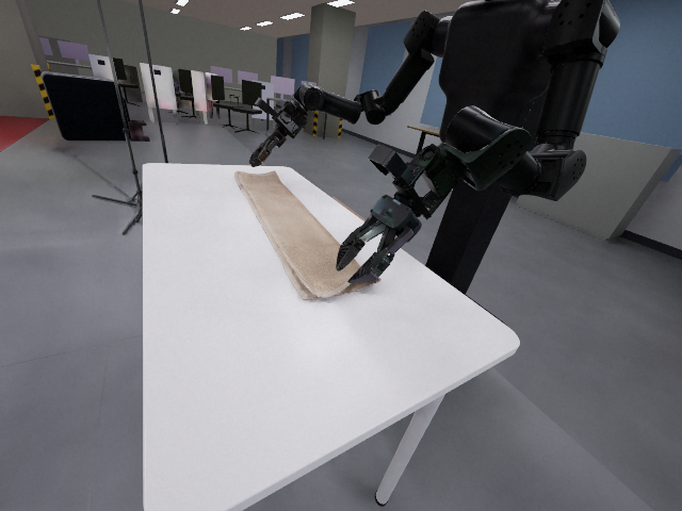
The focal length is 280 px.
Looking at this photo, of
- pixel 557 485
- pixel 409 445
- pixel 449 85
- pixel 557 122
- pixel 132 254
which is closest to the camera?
pixel 557 122

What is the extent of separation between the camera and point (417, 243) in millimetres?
2656

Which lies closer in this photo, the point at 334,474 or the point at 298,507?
the point at 298,507

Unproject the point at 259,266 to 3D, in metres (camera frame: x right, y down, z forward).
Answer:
(-0.173, 0.024, 0.598)

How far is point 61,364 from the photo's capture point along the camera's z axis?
1167mm

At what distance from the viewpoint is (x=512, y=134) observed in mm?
425

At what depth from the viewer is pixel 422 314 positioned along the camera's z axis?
0.54 m

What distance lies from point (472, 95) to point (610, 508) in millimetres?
1486

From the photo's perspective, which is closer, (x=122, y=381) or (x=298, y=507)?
(x=298, y=507)

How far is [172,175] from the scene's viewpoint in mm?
1009

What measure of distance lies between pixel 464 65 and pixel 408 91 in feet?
0.91

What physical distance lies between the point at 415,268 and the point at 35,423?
4.538ft

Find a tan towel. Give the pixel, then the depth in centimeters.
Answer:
(303, 260), 63.3 centimeters

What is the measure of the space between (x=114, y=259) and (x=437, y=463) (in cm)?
210.2

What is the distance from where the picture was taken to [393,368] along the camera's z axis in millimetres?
422

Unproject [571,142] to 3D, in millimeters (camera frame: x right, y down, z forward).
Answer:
(508, -250, 621)

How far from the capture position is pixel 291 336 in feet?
1.46

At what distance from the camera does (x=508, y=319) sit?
185.0cm
